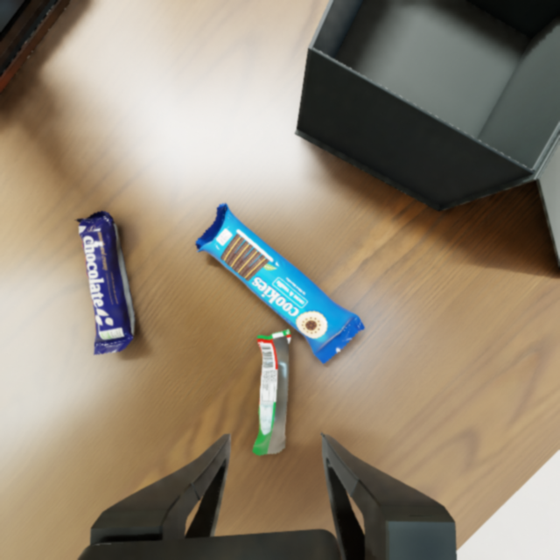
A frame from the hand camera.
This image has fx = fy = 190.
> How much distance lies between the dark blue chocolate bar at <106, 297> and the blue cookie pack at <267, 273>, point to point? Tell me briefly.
Close to 6.6 inches.
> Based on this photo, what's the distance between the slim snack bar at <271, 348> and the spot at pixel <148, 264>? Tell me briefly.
About 6.5 inches.
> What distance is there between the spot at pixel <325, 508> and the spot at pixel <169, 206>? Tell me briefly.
I'd say 15.8 inches.
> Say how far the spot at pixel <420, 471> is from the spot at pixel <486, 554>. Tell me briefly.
That's roughly 6.9 inches.
